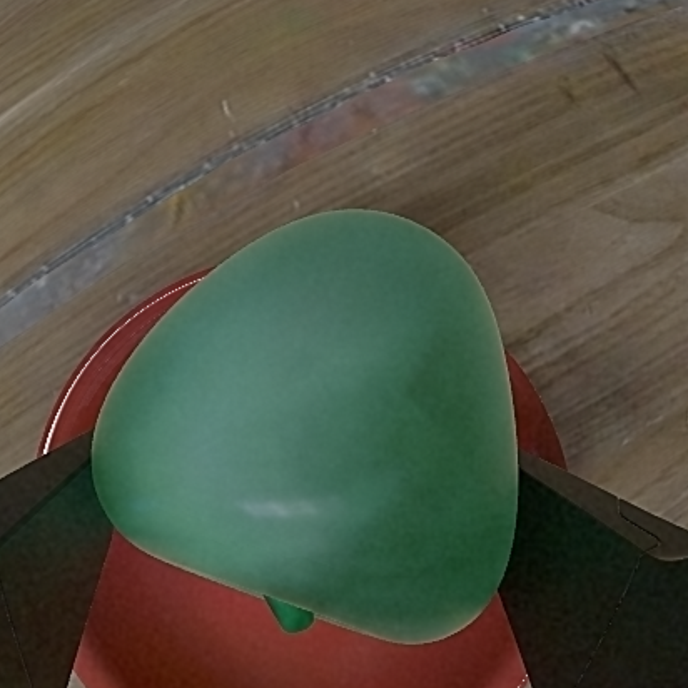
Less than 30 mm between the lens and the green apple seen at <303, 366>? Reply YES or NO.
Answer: NO
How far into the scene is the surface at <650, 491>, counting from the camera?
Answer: The photo places the surface at <650, 491> at a depth of 201 mm.
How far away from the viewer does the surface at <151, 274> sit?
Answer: From where the picture was taken, the surface at <151, 274> is about 227 mm away.
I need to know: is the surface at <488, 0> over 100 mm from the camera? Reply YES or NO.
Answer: YES
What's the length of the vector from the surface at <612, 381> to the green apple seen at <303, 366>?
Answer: Measured in 3D, the distance from the surface at <612, 381> to the green apple seen at <303, 366> is 174 mm.
